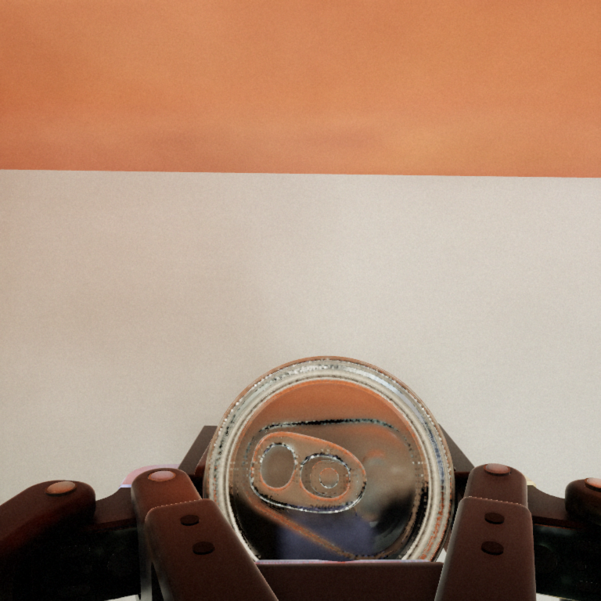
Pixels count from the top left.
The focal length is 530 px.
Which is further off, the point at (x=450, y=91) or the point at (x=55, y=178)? the point at (x=55, y=178)
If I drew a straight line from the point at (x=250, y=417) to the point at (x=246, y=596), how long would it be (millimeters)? 58 millimeters
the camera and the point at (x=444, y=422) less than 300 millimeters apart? yep
